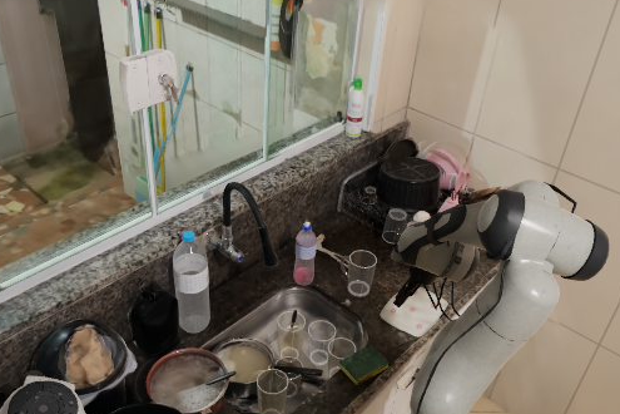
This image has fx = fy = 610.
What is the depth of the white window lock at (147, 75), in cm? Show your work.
Actual span ≈ 12.5 cm
Opposite edges: (142, 54), (155, 105)
Span in the image = sqrt((155 - 142)^2 + (105 - 54)^2) = 53 px
Distance = focal length * actual span / span in the image = 610 * 12.5 / 53 = 143.9 cm
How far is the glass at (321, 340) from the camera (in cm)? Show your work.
Actual span ≈ 13.2 cm
Opposite edges: (321, 319), (321, 364)
Span in the image = 364 - 319 = 45 px
Distance = focal length * actual span / span in the image = 610 * 13.2 / 45 = 178.9 cm
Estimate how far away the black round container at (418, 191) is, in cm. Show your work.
Actual span ≈ 20.5 cm
Opposite edges: (378, 178), (439, 188)
Span in the image = sqrt((439 - 378)^2 + (188 - 178)^2) = 62 px
Distance = focal length * actual span / span in the image = 610 * 20.5 / 62 = 201.7 cm
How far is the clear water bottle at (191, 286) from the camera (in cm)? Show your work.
Actual span ≈ 8.6 cm
Opposite edges: (175, 288), (208, 285)
Span in the image = sqrt((208 - 175)^2 + (288 - 285)^2) = 33 px
Distance = focal length * actual span / span in the image = 610 * 8.6 / 33 = 159.0 cm
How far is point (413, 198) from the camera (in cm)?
199.2
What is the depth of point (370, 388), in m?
1.54
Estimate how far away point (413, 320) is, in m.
1.76
